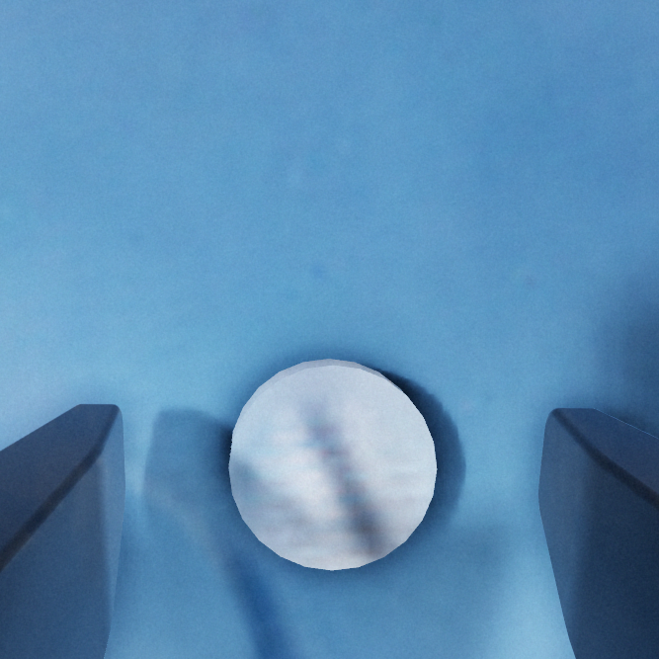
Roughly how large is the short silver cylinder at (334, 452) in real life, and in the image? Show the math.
Physical size ≈ 2.0 cm
Edges: (319, 568), (346, 361)
Size in the image = √((346 − 319)² + (568 − 361)²) = 209 px
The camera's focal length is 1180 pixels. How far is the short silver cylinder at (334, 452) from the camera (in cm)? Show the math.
Distance from the camera = focal length × physical size / size in the image = 1180 × 2.0 / 209 = 11.3 cm
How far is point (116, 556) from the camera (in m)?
0.105
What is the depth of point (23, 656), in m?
0.078
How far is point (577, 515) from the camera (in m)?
0.098
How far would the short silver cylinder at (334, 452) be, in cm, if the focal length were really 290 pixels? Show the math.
Distance from the camera = focal length × physical size / size in the image = 290 × 2.0 / 209 = 2.8 cm
